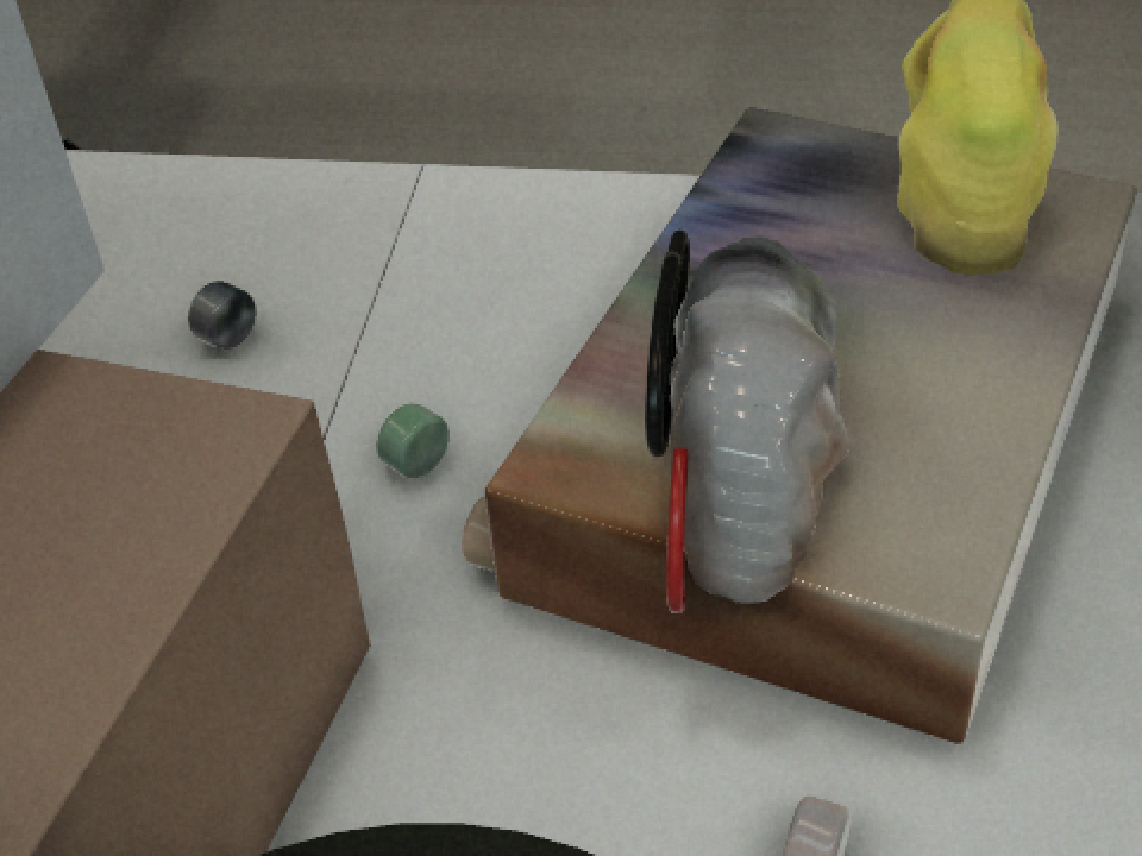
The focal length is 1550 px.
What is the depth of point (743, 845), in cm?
37.4
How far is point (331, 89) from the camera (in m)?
2.051
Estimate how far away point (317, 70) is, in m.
2.087
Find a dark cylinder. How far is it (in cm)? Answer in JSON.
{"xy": [222, 312], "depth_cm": 49.9}
